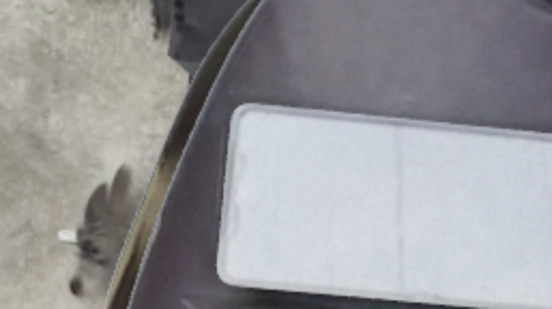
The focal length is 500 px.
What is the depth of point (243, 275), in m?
0.206
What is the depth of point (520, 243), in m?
0.212
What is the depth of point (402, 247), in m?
0.210
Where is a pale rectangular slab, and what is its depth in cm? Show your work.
Pixel: (340, 213)
Opposite edges: (409, 302), (426, 120)
Apparent size = sqrt((426 - 409)^2 + (302 - 120)^2) = 183 px
True size: about 7.7 cm
Distance = focal length * true size / apparent size = 500 * 7.7 / 183 = 21.0 cm
